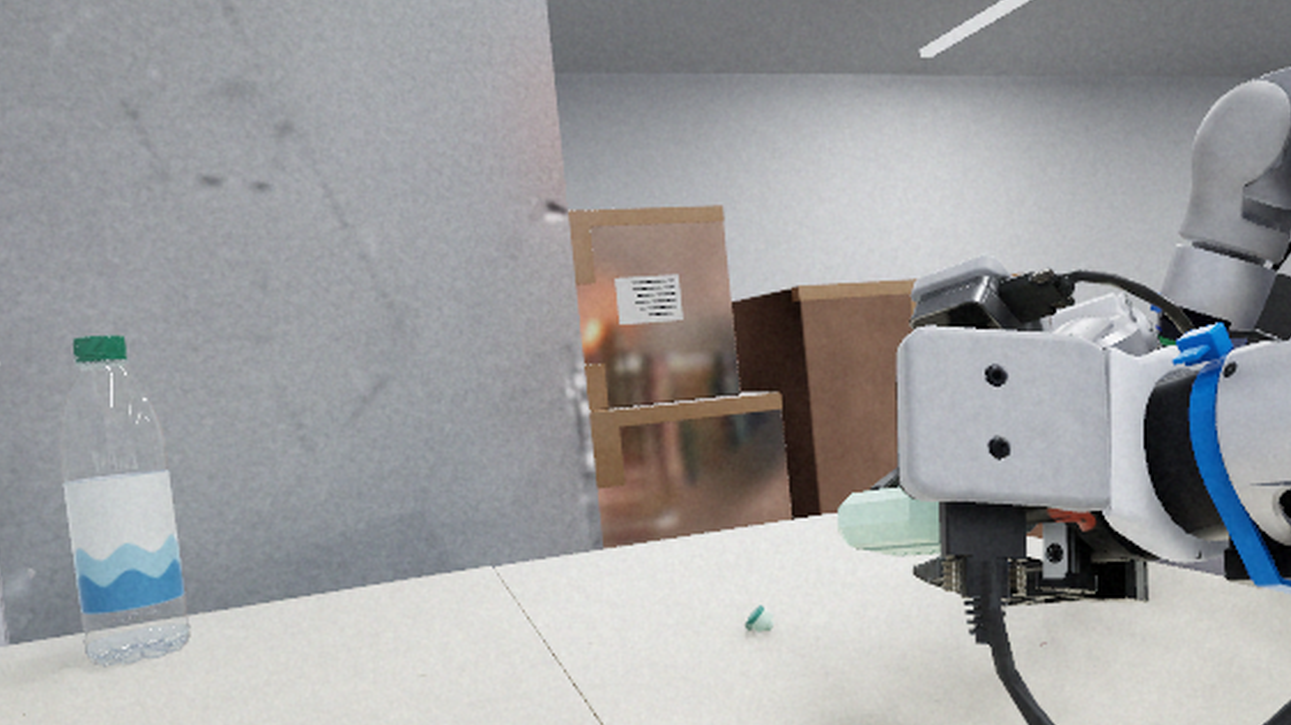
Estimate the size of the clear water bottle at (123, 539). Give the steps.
Real span ≈ 20.5 cm
Edge pixels: (100, 361), (140, 660)
Span in the image = √((140 - 100)² + (660 - 361)²) = 302 px
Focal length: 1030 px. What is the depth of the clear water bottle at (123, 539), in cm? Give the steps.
Distance = focal length · real span / span in the image = 1030 · 20.5 / 302 = 69.9 cm
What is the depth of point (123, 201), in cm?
94.4
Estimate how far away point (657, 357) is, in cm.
158.0
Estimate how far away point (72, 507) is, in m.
0.691
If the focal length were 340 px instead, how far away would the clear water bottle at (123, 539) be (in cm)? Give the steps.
Distance = focal length · real span / span in the image = 340 · 20.5 / 302 = 23.1 cm
